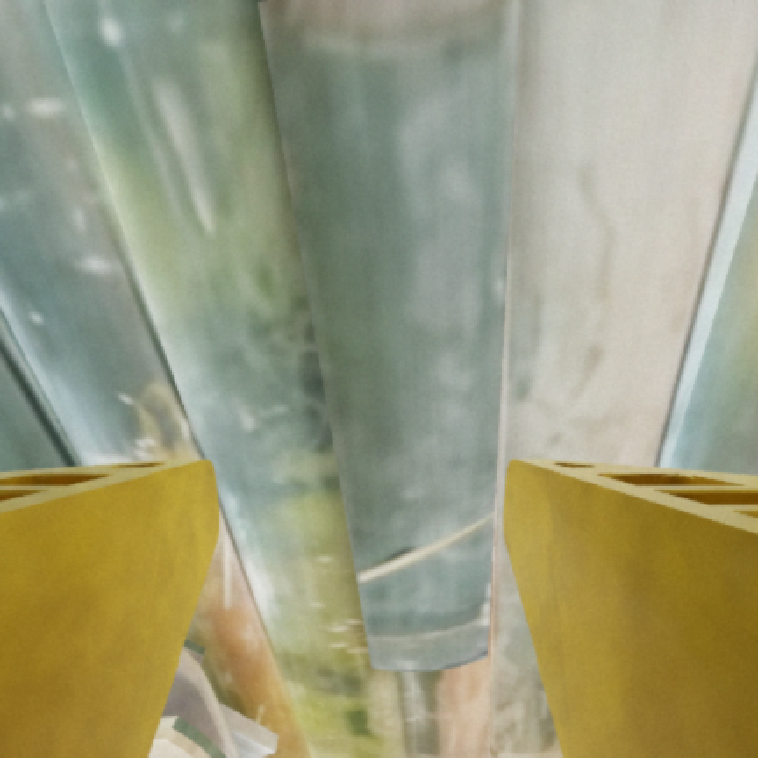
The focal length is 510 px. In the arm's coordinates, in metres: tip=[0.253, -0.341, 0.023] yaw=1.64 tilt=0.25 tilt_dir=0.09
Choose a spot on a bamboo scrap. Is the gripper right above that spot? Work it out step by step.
Bamboo scrap: pixel (260, 736)
Spot straight below the gripper: (364, 358)
Offset right in the image ≈ -0.047 m
Offset up in the image ≈ -0.182 m
Image right, in the arm's axes = (cos(yaw), sin(yaw)) = (cos(1.64), sin(1.64)) = (-0.069, 0.998)
Image up, in the arm's axes = (-sin(yaw), cos(yaw)) = (-0.998, -0.069)
Move = offset right * image right + offset up * image up = -0.047 * (-0.069, 0.998) + (-0.182) * (-0.998, -0.069) = (0.185, -0.034) m
New position = tip + move = (0.253, -0.341) + (0.185, -0.034) = (0.438, -0.375) m
Length of the move = sqrt(0.185^2 + (-0.034)^2) = 0.188 m
Lined up (within 0.02 m)? 0.188 >= 0.02, so no
